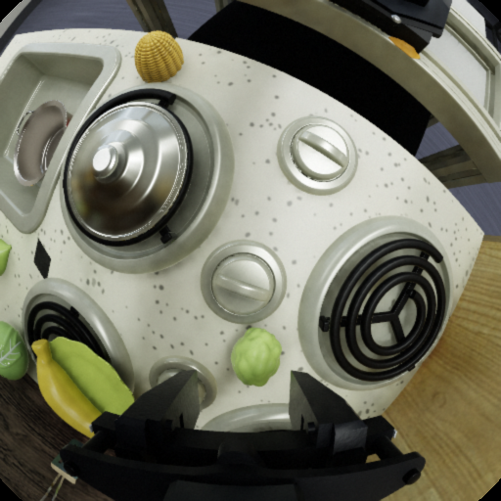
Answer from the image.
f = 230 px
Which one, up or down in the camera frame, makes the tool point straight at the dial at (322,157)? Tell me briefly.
Move the hand up.
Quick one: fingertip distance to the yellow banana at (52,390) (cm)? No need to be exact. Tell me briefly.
It measures 15 centimeters.
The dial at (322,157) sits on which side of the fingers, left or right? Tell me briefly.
Right.
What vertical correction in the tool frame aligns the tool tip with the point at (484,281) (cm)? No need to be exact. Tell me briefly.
Go 5 centimeters up.
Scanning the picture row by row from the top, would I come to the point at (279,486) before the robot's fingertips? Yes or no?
No.
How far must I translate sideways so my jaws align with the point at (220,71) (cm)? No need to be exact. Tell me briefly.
Around 2 centimeters to the left.
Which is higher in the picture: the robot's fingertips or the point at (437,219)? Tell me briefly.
In the picture, the point at (437,219) appears higher than the robot's fingertips.
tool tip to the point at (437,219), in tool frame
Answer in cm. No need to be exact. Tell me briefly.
Travel 15 centimeters to the right, 10 centimeters up and 3 centimeters forward.
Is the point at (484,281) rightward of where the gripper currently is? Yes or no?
Yes
